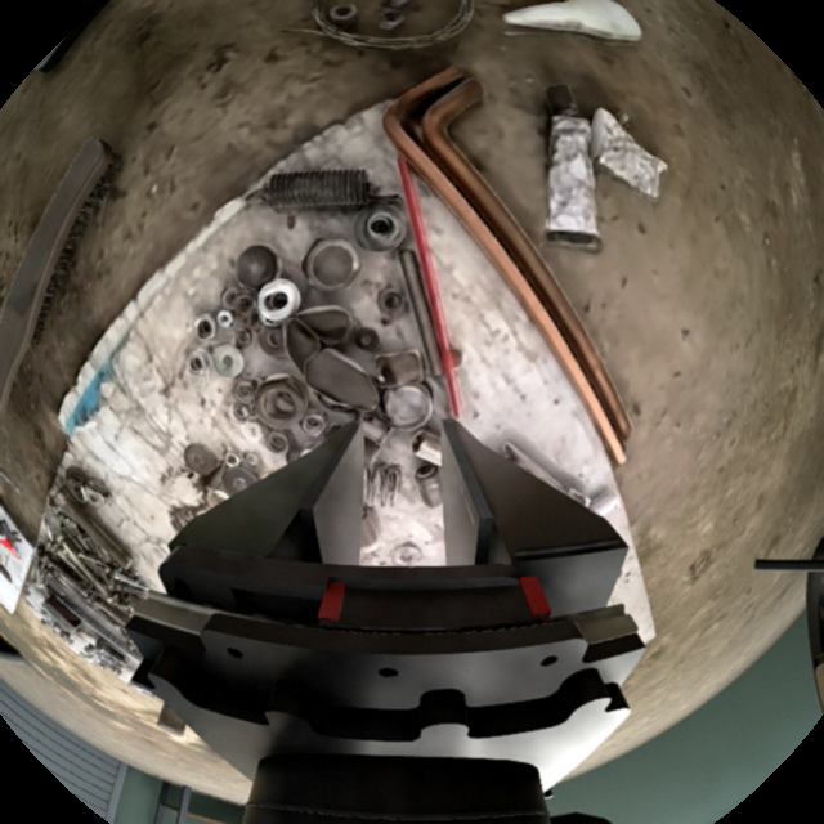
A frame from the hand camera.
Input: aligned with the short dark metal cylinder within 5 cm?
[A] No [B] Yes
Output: B
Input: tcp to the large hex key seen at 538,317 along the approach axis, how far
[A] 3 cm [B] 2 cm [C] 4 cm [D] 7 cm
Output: C
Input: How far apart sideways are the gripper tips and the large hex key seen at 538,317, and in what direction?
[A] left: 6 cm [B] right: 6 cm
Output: B
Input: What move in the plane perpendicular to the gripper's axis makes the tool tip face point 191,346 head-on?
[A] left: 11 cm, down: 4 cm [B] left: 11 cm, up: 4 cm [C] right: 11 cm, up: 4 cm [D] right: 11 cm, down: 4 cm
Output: B
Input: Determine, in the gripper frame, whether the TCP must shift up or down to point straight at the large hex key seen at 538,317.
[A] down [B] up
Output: B
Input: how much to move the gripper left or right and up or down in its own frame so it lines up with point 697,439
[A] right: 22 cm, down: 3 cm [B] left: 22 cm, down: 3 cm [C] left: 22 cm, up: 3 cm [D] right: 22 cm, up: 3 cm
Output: A
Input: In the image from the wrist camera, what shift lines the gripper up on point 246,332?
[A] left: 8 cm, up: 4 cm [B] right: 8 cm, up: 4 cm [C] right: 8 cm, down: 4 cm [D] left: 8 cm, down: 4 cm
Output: A
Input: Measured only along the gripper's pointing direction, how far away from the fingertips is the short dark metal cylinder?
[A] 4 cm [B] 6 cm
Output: A
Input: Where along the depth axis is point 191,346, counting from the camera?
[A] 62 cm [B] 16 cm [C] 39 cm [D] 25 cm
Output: B
